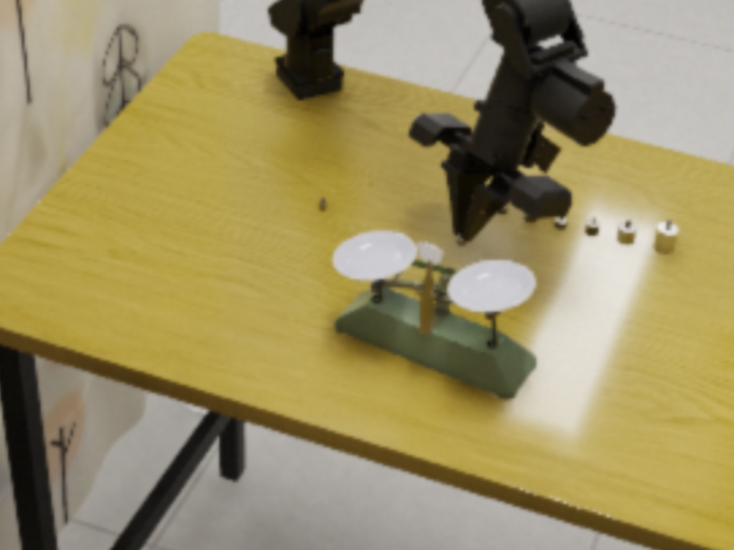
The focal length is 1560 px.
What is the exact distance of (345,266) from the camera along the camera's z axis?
1.500 metres

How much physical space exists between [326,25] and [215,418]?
66.4cm

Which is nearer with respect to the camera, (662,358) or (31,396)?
(662,358)

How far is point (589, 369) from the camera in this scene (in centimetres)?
151.6

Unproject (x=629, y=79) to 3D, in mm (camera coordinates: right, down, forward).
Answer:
(569, -423, 3354)

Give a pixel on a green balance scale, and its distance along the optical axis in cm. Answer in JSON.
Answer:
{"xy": [410, 321], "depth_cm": 150.8}

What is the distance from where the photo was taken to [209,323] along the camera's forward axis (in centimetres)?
154.5

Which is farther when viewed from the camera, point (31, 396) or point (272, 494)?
point (272, 494)

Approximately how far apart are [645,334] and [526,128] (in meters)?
0.240

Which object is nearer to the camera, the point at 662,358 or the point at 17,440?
the point at 662,358

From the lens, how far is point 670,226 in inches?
65.05

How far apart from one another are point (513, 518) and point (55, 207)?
97.6 cm

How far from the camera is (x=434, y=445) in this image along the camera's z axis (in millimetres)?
1426

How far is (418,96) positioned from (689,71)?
5.429 ft

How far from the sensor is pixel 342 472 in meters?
2.411

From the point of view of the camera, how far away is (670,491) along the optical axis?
1393 mm

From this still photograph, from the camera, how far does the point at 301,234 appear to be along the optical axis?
166.3 centimetres

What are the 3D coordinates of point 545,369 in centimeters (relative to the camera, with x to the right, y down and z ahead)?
(17.5, 9.3, 151.3)
